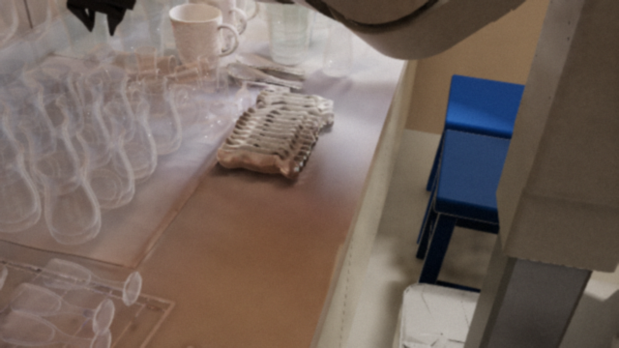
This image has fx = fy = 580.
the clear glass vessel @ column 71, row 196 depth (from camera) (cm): 55.3
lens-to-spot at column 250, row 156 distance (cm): 70.0
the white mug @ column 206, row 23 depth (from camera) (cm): 88.4
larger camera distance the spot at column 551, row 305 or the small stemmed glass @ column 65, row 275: spot at column 551, row 305
